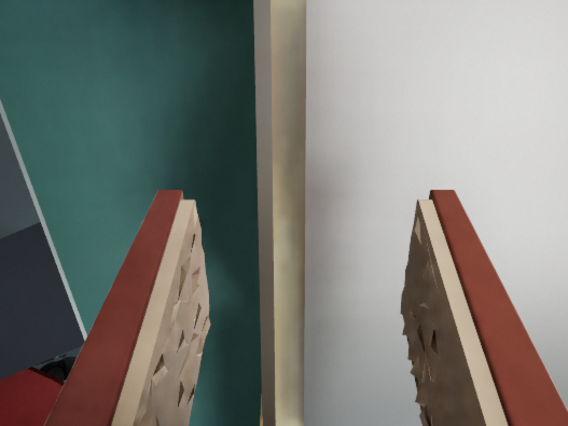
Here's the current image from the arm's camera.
* **point [198, 271] distance from viewpoint:** 8.0 centimetres.
* **depth order point [204, 298] vs point [328, 151] - farther:** Point [328, 151].
* **point [430, 122] depth estimate:** 12.2 centimetres.
* **point [555, 182] camera depth:** 12.6 centimetres.
* **camera range to point [375, 376]:** 14.2 centimetres.
* **range point [502, 301] to point [555, 182]:** 7.6 centimetres.
* **point [502, 301] depth value:** 6.2 centimetres.
